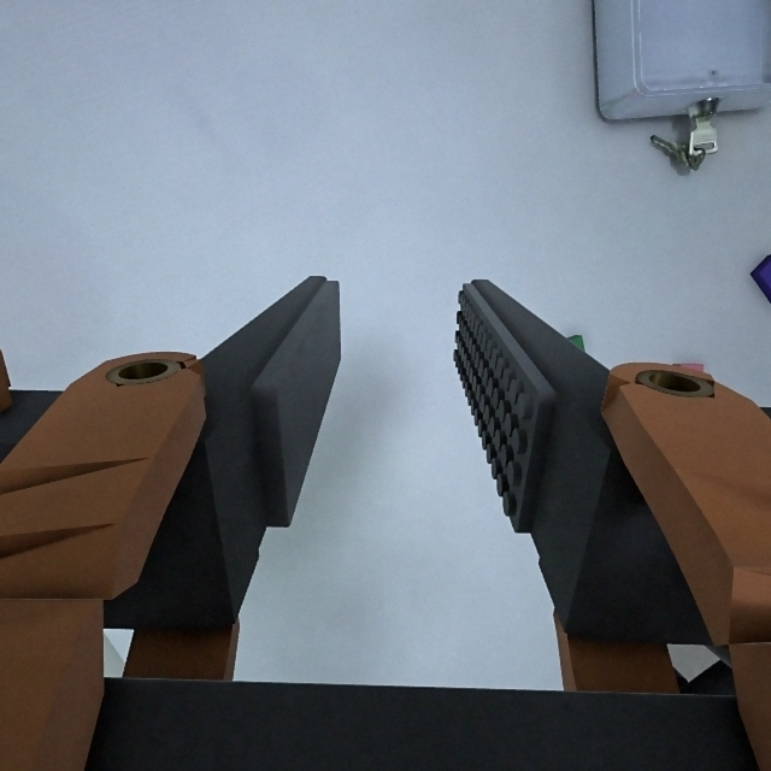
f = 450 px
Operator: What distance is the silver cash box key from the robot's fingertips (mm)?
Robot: 293mm from the fingertips.
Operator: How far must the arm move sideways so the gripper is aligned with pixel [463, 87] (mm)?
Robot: 39mm to the right or so.
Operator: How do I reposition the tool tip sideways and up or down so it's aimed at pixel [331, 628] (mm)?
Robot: Shift it 41mm to the left and 241mm down.
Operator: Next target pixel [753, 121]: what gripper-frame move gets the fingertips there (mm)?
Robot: 238mm to the right, 69mm up and 245mm forward in the gripper frame.
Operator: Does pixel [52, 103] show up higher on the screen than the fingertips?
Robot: Yes.
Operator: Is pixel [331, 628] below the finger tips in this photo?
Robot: Yes.
